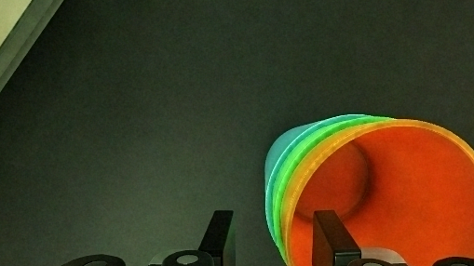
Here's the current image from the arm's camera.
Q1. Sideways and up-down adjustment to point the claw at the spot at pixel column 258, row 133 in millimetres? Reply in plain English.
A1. For a straight-on approach to the spot at pixel column 258, row 133, shift the end effector 7 mm left and 25 mm up.

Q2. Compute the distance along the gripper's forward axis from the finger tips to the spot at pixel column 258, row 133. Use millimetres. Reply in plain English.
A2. The along-axis distance from the fingertips to the spot at pixel column 258, row 133 works out to 119 mm.

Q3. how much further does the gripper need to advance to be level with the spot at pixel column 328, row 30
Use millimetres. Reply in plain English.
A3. The fingertips would come level with the spot at pixel column 328, row 30 after a forward move of 125 mm.

